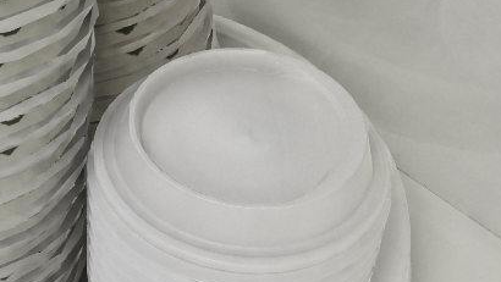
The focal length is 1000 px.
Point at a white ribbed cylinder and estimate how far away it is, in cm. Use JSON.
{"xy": [255, 121], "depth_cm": 30.1}
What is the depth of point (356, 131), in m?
0.296
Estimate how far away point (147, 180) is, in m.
0.273
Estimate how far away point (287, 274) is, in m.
0.273
